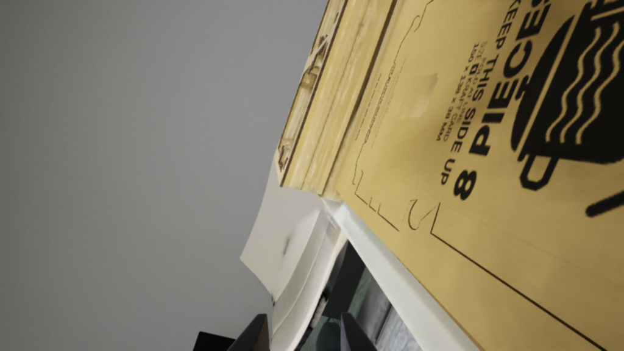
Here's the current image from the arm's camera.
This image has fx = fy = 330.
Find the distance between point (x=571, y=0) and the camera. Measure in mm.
It's about 172 millimeters away.
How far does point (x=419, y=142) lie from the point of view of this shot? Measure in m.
Somewhere near 0.283 meters.
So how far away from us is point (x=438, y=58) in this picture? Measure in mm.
Close to 301 millimeters.
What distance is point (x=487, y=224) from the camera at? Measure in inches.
Roughly 7.0 inches from the viewpoint.
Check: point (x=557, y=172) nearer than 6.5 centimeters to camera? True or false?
False
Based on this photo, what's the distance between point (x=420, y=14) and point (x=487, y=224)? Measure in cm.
Just about 29.7 centimeters.
